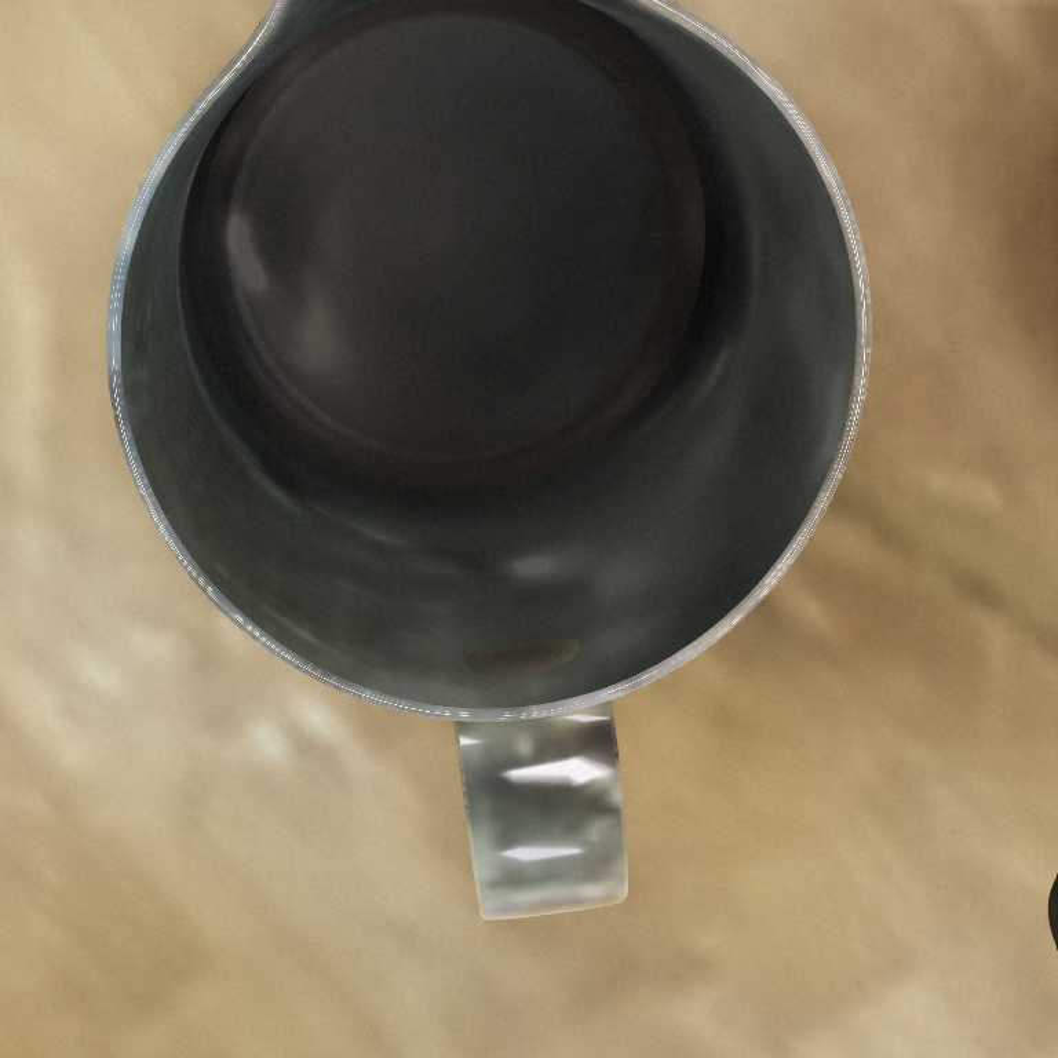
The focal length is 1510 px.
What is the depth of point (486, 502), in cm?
22.1
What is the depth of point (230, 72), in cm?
12.9
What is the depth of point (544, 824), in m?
0.151
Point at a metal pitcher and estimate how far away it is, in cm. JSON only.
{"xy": [339, 332], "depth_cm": 21.9}
